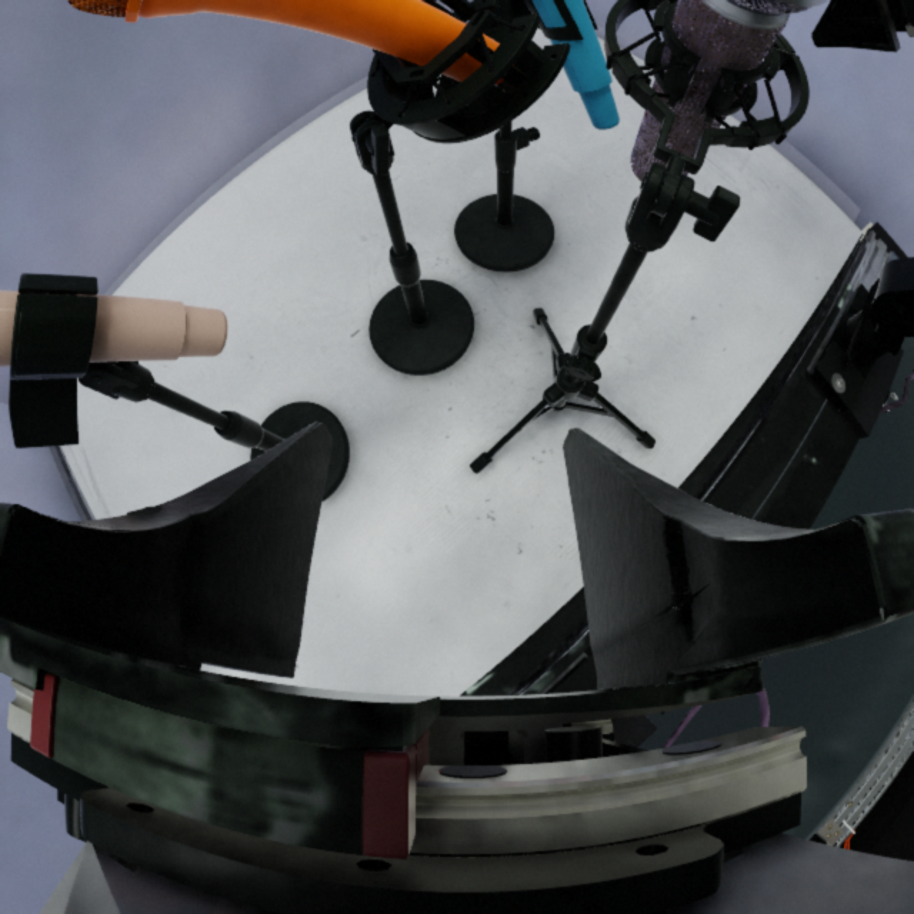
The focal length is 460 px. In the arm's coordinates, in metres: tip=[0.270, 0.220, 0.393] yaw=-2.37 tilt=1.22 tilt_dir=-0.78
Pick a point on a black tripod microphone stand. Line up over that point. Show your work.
Black tripod microphone stand: at (666, 196)
Where the gripper would land: (469, 496)
Error right in the picture ~ 0.082 m
Error up in the picture ~ 0.082 m
Picture right, in the arm's axes = (cos(yaw), sin(yaw)) = (cos(-2.37), sin(-2.37)) = (-0.717, -0.697)
Picture up, in the arm's axes = (-sin(yaw), cos(yaw)) = (0.697, -0.717)
Move = error right * picture right + error up * picture up = 0.082 * (-0.717, -0.697) + 0.082 * (0.697, -0.717) = (-0.002, -0.116) m
Target = tip + move = (0.270, 0.220) + (-0.002, -0.116) = (0.268, 0.104) m
Distance to move = sqrt((-0.002)**2 + (-0.116)**2) = 0.116 m
Lined up before moving (within 0.02 m)? 0.116 >= 0.02, so no
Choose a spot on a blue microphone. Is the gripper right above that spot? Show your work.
Blue microphone: at (590, 54)
Where the gripper would land: (469, 496)
Error right in the picture ~ 0.090 m
Error up in the picture ~ 0.259 m
Picture right, in the arm's axes = (cos(yaw), sin(yaw)) = (cos(-2.37), sin(-2.37)) = (-0.717, -0.697)
Picture up, in the arm's axes = (-sin(yaw), cos(yaw)) = (0.697, -0.717)
Move = error right * picture right + error up * picture up = 0.090 * (-0.717, -0.697) + 0.259 * (0.697, -0.717) = (0.116, -0.248) m
Target = tip + move = (0.270, 0.220) + (0.116, -0.248) = (0.386, -0.028) m
Distance to move = sqrt(0.116**2 + (-0.248)**2) = 0.274 m
Lined up (within 0.02 m)? 0.274 >= 0.02, so no
